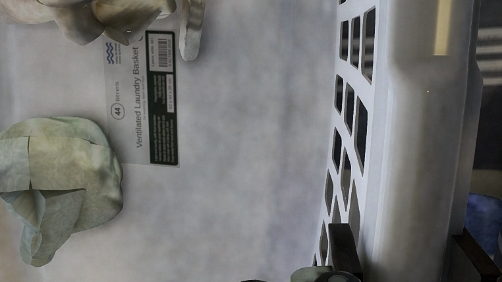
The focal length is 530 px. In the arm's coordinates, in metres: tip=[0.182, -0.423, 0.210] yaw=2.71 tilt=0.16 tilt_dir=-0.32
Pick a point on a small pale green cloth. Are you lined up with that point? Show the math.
Small pale green cloth: at (62, 157)
Where the gripper would land: (388, 112)
Gap right in the picture: about -0.231 m
Gap up in the picture: about -0.032 m
Picture right, in the arm's axes = (cos(yaw), sin(yaw)) = (cos(2.71), sin(2.71)) = (-0.908, 0.418)
Picture up, in the arm's axes = (-sin(yaw), cos(yaw)) = (-0.418, -0.908)
Move = gap right * picture right + gap up * picture up = -0.231 * (-0.908, 0.418) + (-0.032) * (-0.418, -0.908) = (0.223, -0.068) m
Goal = tip + move = (0.182, -0.423) + (0.223, -0.068) = (0.405, -0.491) m
Length of the move = sqrt(0.223^2 + (-0.068)^2) = 0.233 m
Lined up (within 0.02 m)? 0.233 >= 0.02, so no
